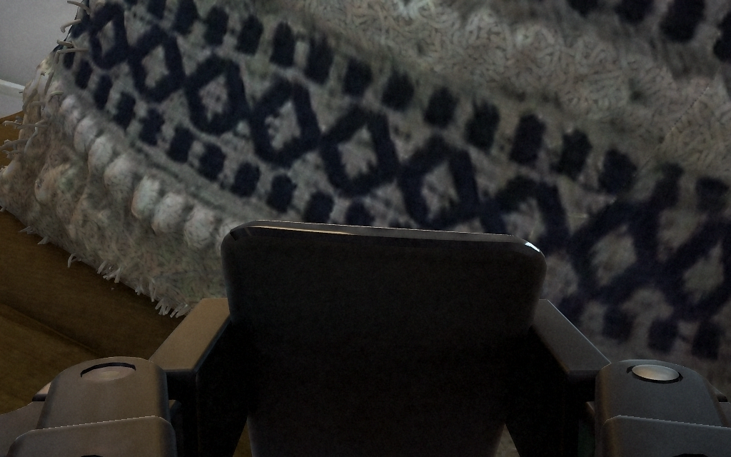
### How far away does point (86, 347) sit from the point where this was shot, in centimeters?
About 41.3 cm.

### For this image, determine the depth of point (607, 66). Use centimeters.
About 31.8 cm.

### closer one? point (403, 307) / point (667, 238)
Point (403, 307).

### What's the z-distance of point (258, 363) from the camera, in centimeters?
About 11.3 cm.

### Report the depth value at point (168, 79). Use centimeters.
About 39.5 cm.

